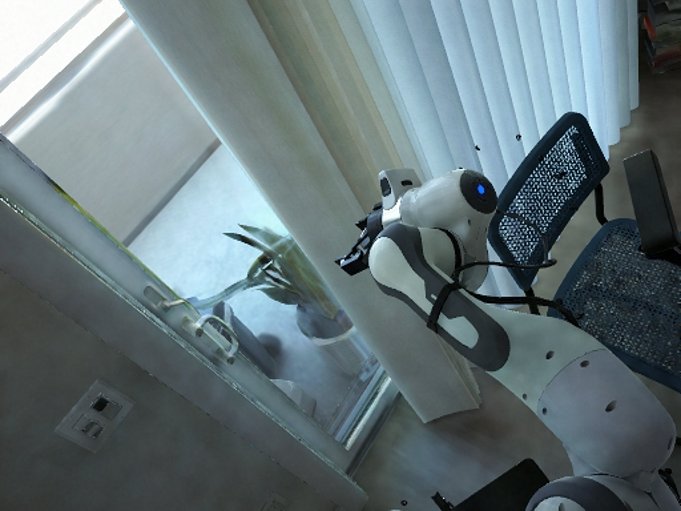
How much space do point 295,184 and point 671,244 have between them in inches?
26.34

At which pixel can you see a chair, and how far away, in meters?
[592,170], 1.618 meters

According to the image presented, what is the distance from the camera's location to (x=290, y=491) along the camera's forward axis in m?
1.656

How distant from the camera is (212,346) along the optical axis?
1.372 metres

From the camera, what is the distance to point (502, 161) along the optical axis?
5.787ft

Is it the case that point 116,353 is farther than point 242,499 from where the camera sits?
No

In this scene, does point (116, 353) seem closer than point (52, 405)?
No

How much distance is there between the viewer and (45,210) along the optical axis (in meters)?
0.996

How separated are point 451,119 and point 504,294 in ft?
2.889

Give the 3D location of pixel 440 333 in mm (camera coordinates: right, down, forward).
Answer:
(124, 96, 700)

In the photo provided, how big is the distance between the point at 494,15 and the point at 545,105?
458mm

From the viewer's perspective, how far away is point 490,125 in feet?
5.411

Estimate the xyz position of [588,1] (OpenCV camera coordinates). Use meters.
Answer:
(0.831, -0.849, 1.902)

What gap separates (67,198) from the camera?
1013mm

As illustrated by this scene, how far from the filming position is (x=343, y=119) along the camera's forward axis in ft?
3.678

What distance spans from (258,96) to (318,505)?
133.7cm

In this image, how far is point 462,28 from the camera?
1.414 meters

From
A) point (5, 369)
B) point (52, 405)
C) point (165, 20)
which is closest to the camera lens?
point (165, 20)
